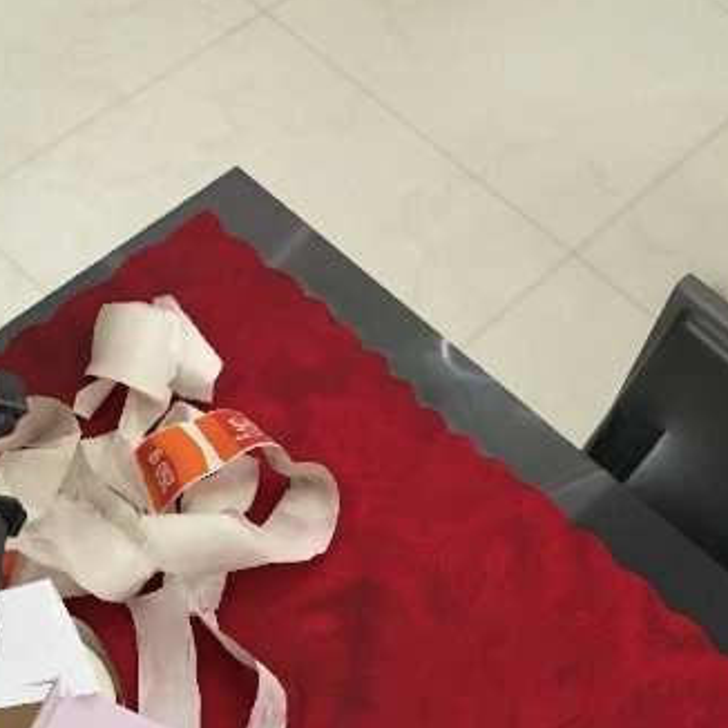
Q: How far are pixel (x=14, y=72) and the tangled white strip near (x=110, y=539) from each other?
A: The straight-line distance between pixel (x=14, y=72) and the tangled white strip near (x=110, y=539) is 1.46 metres.
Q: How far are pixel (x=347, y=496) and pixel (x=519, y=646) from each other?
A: The straight-line distance between pixel (x=347, y=496) and pixel (x=519, y=646) is 0.17 metres.
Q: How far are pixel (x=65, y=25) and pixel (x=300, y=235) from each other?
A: The straight-line distance between pixel (x=65, y=25) and pixel (x=300, y=235) is 1.27 metres.
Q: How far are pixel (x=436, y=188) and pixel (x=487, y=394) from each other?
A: The straight-line distance between pixel (x=436, y=188) and pixel (x=487, y=394) is 1.19 metres.
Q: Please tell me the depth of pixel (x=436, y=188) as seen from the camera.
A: Relative to the camera, pixel (x=436, y=188) sits at a depth of 2.58 metres.
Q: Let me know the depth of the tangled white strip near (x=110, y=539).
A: The photo places the tangled white strip near (x=110, y=539) at a depth of 1.25 metres.
